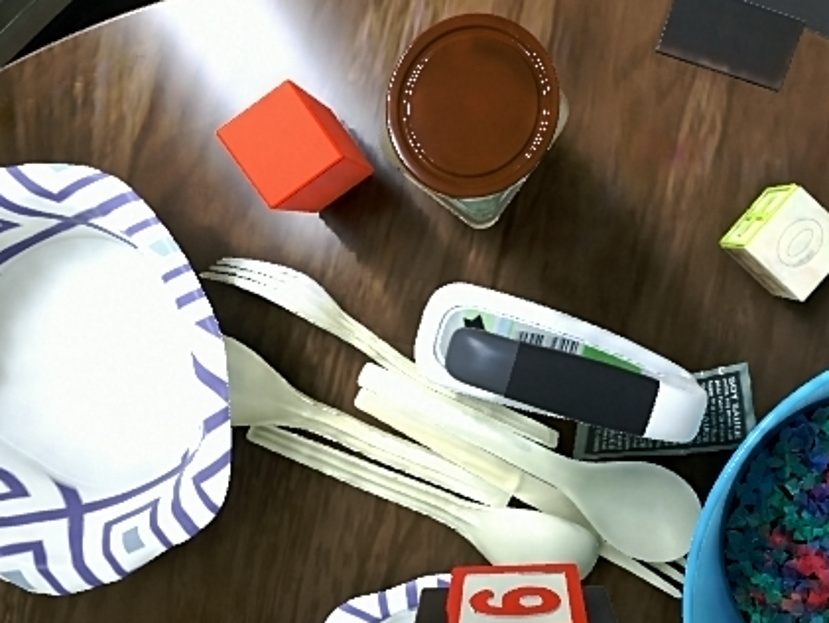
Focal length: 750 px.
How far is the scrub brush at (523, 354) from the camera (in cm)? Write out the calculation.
Real size ~ 10.1 cm
Opposite edges: (421, 324), (704, 409)
Apparent size = sqrt((704 - 421)**2 + (409 - 324)**2) = 295 px
Depth = focal length * real size / apparent size = 750 * 10.1 / 295 = 25.7 cm
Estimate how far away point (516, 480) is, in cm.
29.6
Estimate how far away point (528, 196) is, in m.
0.292
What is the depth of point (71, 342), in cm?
29.3
